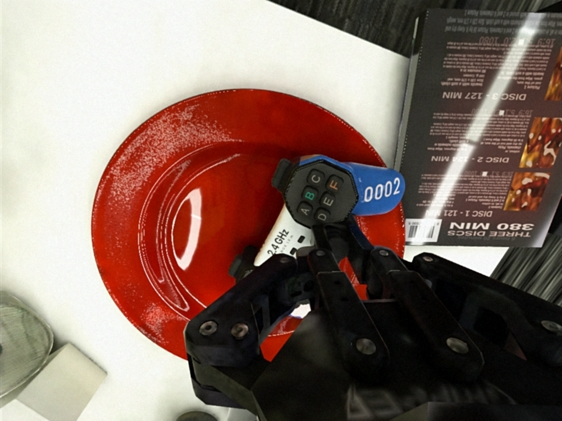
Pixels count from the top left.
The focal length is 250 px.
Question: Please tell me the depth of the spot at (40, 228) as seen from the camera. Give it in mm. Reply in plain English.
Answer: Around 223 millimeters.

Question: Find which of the spot at (48, 115) and the spot at (123, 370) lies farther from the camera. Reply in plain English.
Answer: Probably the spot at (123, 370).

Question: Find the distance between the spot at (175, 283) and the spot at (40, 228). Give it in mm. Reply in plain English.
Answer: Just about 129 millimeters.

Question: the depth at the spot at (447, 109) in mm? Reply in plain English.
Answer: Close to 180 millimeters.

